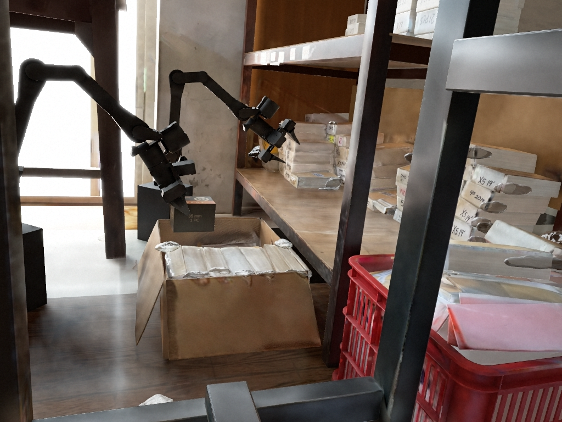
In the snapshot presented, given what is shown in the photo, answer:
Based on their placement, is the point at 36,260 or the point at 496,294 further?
the point at 36,260

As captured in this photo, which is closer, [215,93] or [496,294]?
[496,294]

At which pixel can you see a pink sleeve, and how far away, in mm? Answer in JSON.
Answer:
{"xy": [479, 332], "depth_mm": 596}

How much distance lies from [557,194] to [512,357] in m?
0.632

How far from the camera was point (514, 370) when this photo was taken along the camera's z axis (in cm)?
54.6

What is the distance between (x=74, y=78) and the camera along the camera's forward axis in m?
1.005

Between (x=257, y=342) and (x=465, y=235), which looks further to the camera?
(x=465, y=235)

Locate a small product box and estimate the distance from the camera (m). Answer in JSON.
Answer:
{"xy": [179, 224], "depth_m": 1.193}

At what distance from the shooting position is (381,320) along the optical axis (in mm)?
755

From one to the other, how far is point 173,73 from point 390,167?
0.824 m

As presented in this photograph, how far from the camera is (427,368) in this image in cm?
63.4

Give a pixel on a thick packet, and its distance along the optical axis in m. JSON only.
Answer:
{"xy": [484, 256], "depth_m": 0.732}

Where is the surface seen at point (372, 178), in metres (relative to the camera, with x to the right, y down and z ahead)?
(0.327, -0.115, 1.577)

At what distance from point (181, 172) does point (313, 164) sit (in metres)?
0.773

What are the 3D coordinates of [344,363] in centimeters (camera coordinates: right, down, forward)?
(13.0, 31.0, 89.7)

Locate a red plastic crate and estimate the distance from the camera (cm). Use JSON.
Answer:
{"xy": [471, 385], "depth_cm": 55.3}

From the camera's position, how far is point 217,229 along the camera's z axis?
1.348 metres

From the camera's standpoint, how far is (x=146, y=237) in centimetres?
161.2

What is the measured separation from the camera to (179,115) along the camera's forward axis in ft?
5.036

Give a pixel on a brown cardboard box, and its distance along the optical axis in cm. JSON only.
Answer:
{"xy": [235, 320], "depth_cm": 91.3}

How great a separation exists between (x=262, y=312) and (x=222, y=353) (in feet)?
0.383

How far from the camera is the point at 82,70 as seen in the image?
3.304 feet
